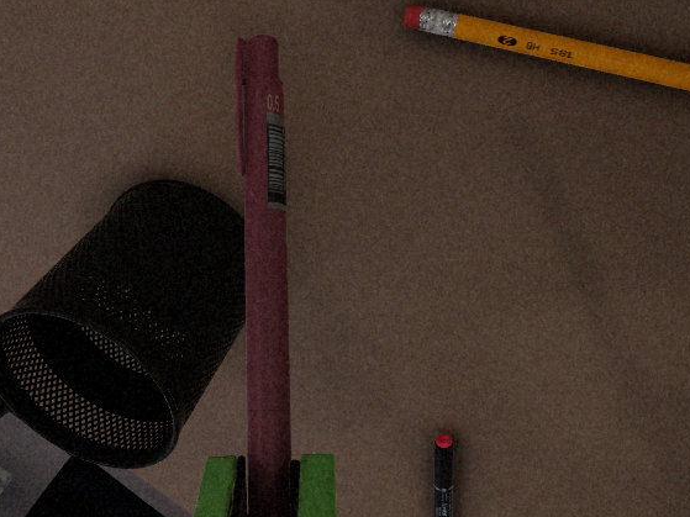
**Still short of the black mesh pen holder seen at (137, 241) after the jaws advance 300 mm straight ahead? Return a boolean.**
False

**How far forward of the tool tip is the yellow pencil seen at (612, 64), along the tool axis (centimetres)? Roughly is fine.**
The gripper's remaining advance to be level with the yellow pencil seen at (612, 64) is 11 cm.

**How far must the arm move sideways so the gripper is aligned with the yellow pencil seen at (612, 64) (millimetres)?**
The off-center distance of the yellow pencil seen at (612, 64) from the gripper centerline is 102 mm to the right.

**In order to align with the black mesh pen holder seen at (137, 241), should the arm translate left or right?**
Relative to the gripper, the black mesh pen holder seen at (137, 241) is on the left.

